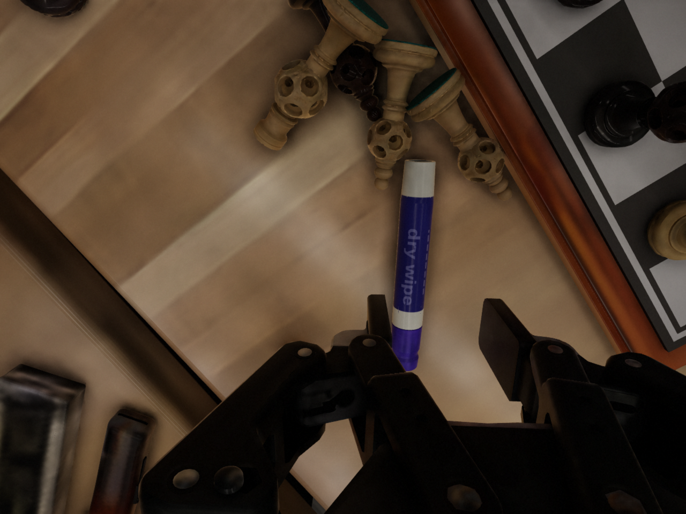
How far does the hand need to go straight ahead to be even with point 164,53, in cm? 7.2 cm
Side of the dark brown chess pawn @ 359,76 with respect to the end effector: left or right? Left
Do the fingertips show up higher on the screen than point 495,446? Yes
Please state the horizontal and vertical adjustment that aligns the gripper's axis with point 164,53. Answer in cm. Left 12.7 cm and up 10.6 cm
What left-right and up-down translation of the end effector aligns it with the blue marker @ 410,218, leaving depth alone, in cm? Left 0.4 cm and up 2.8 cm
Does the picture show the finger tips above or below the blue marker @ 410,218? Below
